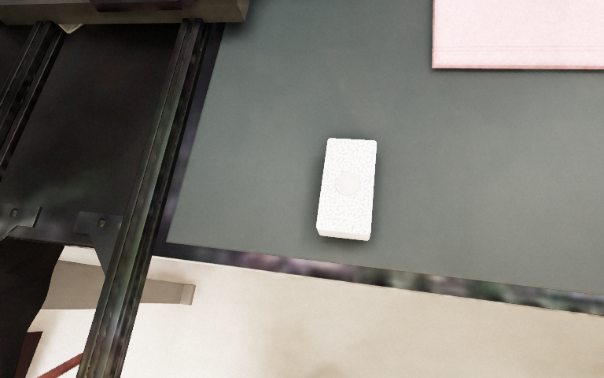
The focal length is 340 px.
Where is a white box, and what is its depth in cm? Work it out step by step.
Location: (343, 164)
Endpoints: (342, 237), (353, 139)
Size in pixels = sqrt((353 - 342)^2 + (237 - 139)^2) = 99 px
Actual size ≈ 7.1 cm
Distance from the camera = focal length * actual size / size in pixels = 340 * 7.1 / 99 = 24.4 cm
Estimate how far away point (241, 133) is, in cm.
28.6
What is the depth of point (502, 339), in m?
0.86
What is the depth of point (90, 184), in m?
0.29
